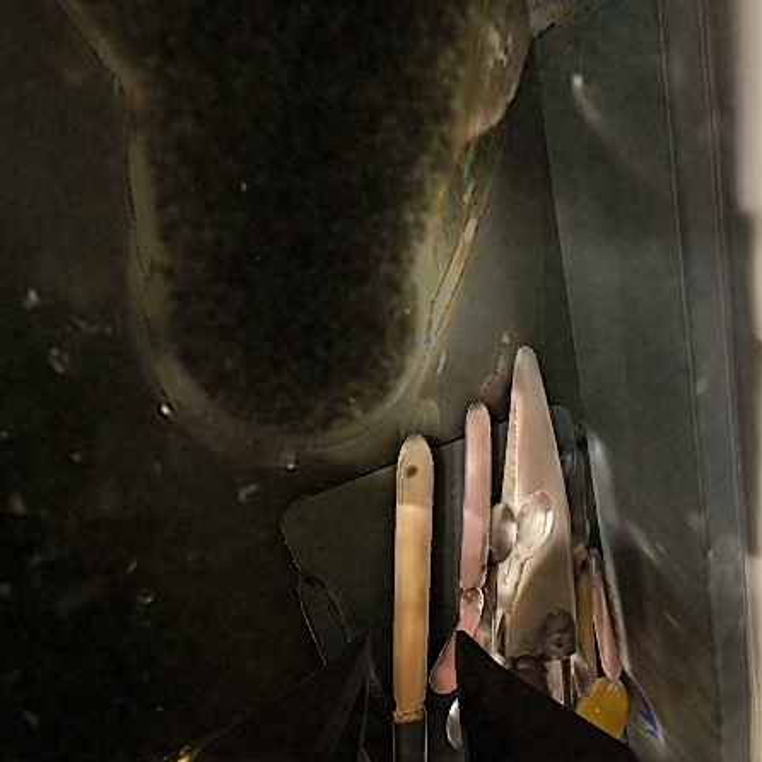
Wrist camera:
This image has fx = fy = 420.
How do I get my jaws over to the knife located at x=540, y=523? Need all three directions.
It's 7.0 cm right, 0.7 cm up and 8.6 cm forward.
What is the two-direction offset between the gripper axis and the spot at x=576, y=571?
The sideways and vertical offset from the gripper's axis to the spot at x=576, y=571 is 9.5 cm right and 2.7 cm down.
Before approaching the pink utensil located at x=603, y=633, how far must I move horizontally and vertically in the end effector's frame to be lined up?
The sideways and vertical offset from the gripper's axis to the pink utensil located at x=603, y=633 is 12.3 cm right and 7.9 cm down.
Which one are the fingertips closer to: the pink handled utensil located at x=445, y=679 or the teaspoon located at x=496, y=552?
That would be the teaspoon.
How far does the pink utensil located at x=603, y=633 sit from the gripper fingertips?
Around 18.7 cm, I'd say.
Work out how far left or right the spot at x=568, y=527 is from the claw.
Just about 8.4 cm right.
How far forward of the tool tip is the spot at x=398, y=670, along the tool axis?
About 6.9 cm along the axis.
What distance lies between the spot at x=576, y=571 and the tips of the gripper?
About 13.9 cm from the spot at x=576, y=571.
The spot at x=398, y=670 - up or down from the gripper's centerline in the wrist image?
Down in the wrist-cam view.
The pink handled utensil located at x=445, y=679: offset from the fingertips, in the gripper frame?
Using the gripper's own axes, the move from the fingertips to the pink handled utensil located at x=445, y=679 is 1.9 cm right, 8.4 cm down and 8.4 cm forward.
